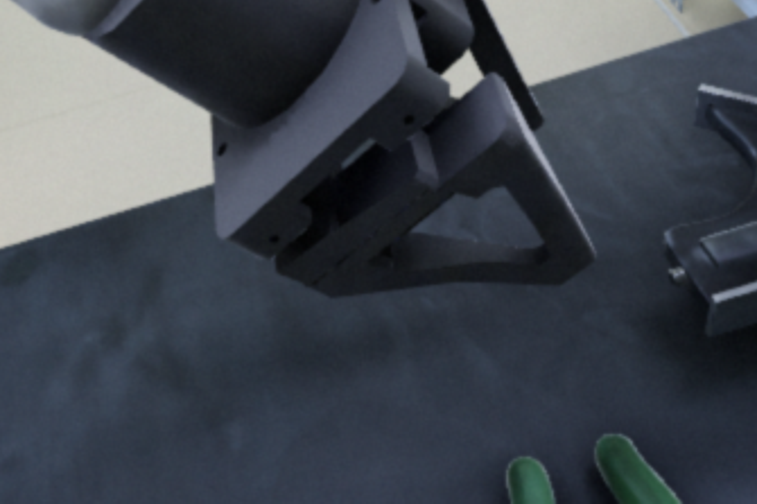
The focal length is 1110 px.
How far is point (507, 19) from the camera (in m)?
1.814
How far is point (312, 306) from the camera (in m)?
0.406
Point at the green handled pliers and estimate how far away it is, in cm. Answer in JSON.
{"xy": [642, 480], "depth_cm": 31.8}
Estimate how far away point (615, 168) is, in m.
0.427
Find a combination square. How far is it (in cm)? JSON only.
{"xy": [735, 270], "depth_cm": 34.4}
